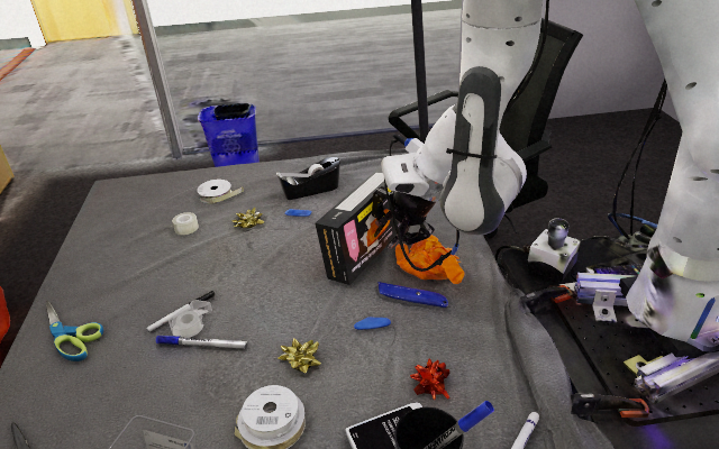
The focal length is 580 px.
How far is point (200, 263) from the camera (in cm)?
121.3
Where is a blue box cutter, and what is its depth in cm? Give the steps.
Pixel: (437, 298)
Edge pixels: (378, 289), (447, 300)
Size in the image = √((447 - 378)² + (300 - 289)²) = 70 px
Real size ≈ 13.0 cm
Depth = focal length × real size / size in the image = 580 × 13.0 / 70 = 107.7 cm
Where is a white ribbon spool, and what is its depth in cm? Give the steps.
Pixel: (265, 403)
Edge pixels: (244, 419), (297, 405)
Size in the image = √((297 - 244)² + (419 - 405)²) = 55 px
Real size ≈ 7.9 cm
Depth = focal length × real size / size in the image = 580 × 7.9 / 55 = 83.3 cm
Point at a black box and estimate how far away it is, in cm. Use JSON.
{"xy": [348, 264], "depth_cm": 110.2}
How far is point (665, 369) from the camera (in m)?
0.856
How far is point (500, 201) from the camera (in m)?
0.869
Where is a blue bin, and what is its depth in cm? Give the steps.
Pixel: (230, 143)
Edge pixels: (205, 137), (255, 132)
Size in the image = √((255 - 205)² + (137 - 132)²) = 50 px
Real size ≈ 23.6 cm
Depth = focal length × real size / size in the image = 580 × 23.6 / 50 = 273.8 cm
